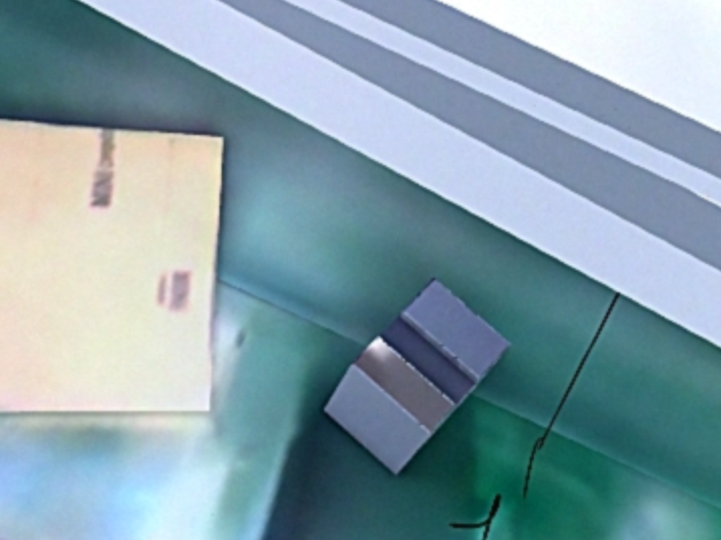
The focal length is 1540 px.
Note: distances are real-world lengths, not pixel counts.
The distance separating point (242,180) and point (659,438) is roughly 2 ft.
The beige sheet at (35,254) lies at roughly 6 ft from the camera.
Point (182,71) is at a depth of 7 ft.
